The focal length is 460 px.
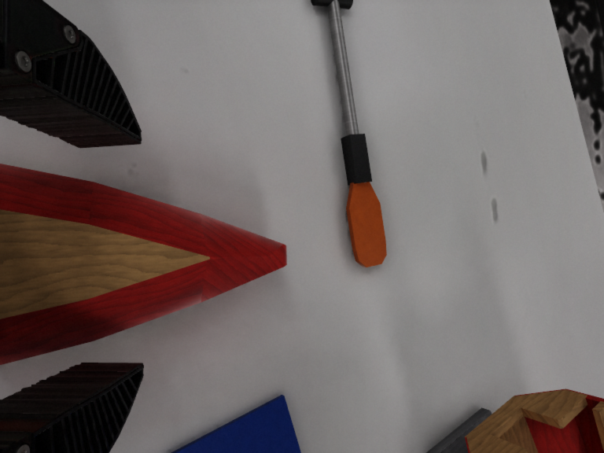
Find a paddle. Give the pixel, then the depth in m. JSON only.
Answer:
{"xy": [370, 231], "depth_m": 0.284}

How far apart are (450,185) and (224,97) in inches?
6.85

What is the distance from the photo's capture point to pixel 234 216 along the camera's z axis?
251 mm

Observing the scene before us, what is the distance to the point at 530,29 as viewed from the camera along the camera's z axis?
15.18 inches

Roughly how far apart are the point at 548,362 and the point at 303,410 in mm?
226

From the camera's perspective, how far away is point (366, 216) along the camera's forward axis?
284mm

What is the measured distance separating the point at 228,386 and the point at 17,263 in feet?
0.425

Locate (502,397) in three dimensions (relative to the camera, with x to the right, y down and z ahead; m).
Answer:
(0.150, 0.128, 0.344)

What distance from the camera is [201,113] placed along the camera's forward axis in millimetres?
246

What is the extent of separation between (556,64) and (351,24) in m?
0.217

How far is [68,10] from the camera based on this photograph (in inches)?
8.57

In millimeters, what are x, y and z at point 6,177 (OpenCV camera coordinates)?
(-106, -18, 165)

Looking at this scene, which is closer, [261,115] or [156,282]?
[156,282]

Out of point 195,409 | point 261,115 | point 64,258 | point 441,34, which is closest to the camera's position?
point 64,258

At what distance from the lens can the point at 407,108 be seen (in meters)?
0.315

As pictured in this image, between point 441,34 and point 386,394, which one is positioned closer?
point 386,394

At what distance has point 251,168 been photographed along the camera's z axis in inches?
10.14

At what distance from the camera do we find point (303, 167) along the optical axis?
27.3 centimetres
